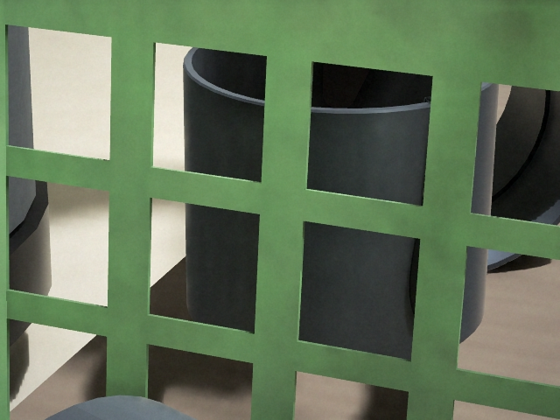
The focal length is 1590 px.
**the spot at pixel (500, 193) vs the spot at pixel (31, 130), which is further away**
The spot at pixel (31, 130)

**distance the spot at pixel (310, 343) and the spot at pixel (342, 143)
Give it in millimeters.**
Roughly 72 millimetres

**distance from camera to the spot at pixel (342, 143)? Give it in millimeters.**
Roughly 345 millimetres

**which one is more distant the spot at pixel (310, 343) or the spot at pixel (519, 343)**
The spot at pixel (519, 343)

